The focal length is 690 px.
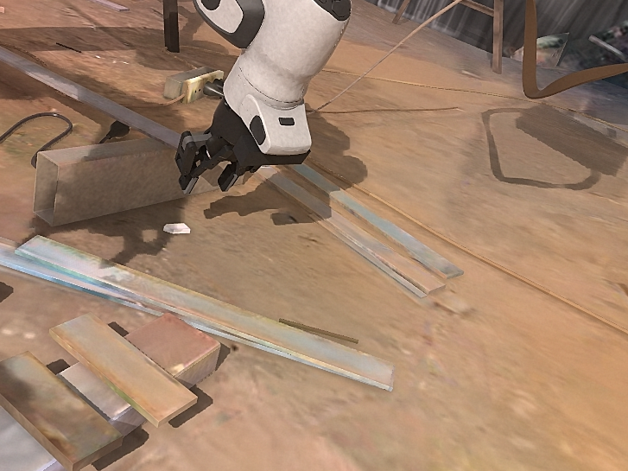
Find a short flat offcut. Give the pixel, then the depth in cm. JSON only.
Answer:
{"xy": [143, 383], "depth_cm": 64.2}

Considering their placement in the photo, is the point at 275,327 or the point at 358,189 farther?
the point at 358,189

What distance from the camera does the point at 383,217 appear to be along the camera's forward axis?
125.0 centimetres

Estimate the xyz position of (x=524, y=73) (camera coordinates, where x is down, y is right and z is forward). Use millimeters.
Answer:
(-270, 351, 1154)

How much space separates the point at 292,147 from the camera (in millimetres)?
796

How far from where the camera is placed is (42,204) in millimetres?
959

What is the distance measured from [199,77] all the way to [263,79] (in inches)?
33.24

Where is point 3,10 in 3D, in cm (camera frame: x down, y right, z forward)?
(-57.7, -79.8, 179.0)

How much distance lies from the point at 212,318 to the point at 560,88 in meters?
0.630

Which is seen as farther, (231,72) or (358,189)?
(358,189)

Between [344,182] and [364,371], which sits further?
[344,182]

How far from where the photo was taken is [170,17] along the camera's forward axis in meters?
1.871

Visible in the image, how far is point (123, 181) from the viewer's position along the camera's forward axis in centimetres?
99.6

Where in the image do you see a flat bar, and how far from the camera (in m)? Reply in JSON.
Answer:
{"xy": [106, 276], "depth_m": 0.843}

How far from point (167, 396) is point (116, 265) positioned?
284mm

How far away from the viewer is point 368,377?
31.63 inches

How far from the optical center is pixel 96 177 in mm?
952

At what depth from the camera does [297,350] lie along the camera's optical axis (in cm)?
81.3

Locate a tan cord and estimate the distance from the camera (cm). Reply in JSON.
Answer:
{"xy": [567, 302], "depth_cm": 114.2}

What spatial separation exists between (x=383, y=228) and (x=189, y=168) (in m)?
0.433
